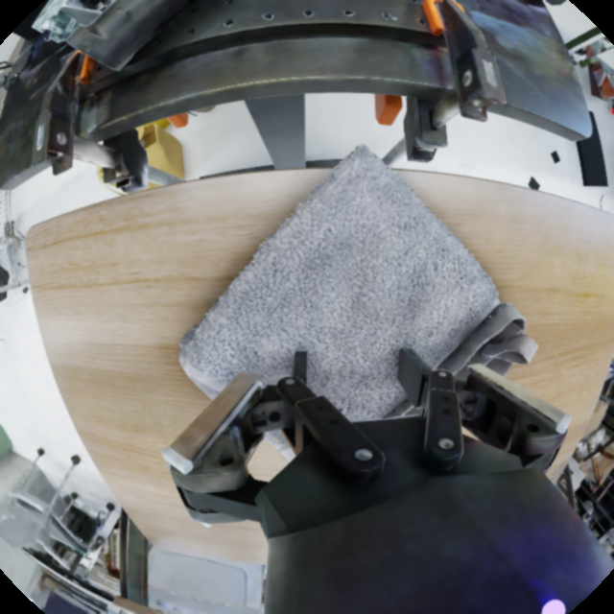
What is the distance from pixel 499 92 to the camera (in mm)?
89

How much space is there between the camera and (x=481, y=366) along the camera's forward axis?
4.48 inches

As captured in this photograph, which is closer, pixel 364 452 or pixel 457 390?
pixel 364 452

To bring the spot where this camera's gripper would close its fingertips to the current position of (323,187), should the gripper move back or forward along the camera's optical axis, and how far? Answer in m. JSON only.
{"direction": "back", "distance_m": 0.037}

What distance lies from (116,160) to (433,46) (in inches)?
10.22

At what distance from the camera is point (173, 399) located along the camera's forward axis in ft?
0.616

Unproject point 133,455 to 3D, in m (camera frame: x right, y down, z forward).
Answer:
(-0.168, 0.144, 0.207)

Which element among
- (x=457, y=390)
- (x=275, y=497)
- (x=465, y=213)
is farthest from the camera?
(x=465, y=213)

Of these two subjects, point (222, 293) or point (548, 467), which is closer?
point (548, 467)

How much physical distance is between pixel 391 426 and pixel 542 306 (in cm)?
18.8

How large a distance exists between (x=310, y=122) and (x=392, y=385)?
2.830 feet

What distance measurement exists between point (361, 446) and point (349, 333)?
0.319ft

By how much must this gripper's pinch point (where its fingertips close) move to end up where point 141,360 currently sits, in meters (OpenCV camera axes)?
(-0.152, 0.005, 0.011)

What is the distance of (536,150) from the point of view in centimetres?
73.8

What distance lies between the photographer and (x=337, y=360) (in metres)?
0.166

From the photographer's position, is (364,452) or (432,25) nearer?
(364,452)

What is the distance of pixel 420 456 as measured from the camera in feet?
0.235

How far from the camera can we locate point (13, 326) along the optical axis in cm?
92.0

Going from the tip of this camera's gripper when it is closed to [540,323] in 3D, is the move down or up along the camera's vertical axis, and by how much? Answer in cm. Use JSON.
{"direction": "up", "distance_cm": 2.0}

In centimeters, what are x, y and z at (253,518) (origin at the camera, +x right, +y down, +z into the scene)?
(-1.6, 6.2, 6.4)

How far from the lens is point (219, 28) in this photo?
0.105 meters

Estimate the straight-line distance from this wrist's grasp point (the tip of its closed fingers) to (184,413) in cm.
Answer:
13.5

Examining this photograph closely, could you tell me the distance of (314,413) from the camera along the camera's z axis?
0.290ft

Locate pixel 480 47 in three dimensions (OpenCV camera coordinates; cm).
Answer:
(9.4, -14.1, 8.1)

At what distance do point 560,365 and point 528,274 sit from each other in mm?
115

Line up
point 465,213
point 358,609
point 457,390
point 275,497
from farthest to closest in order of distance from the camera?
point 465,213, point 457,390, point 275,497, point 358,609

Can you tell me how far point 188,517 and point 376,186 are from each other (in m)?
0.361
